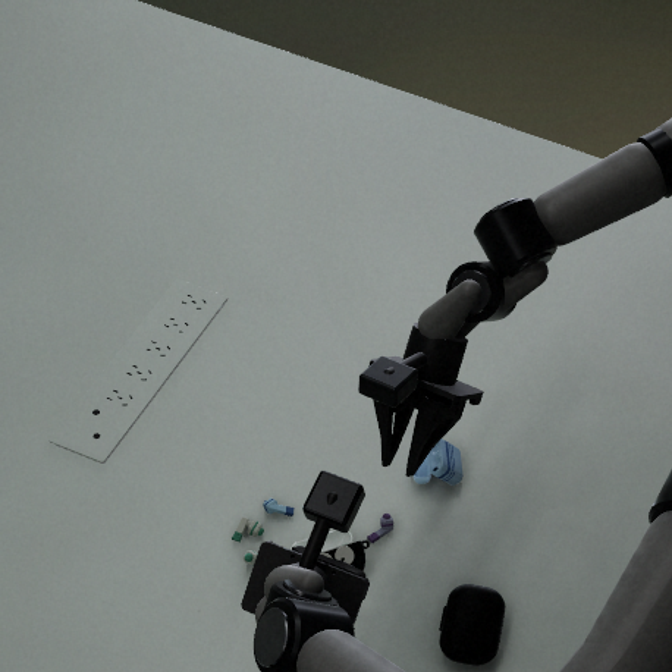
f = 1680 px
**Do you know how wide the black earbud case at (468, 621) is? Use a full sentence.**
The black earbud case at (468, 621) is approximately 0.06 m in width.

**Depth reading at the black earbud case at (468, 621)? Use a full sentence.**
Along the camera's viewing axis, the black earbud case at (468, 621) is 1.68 m out.

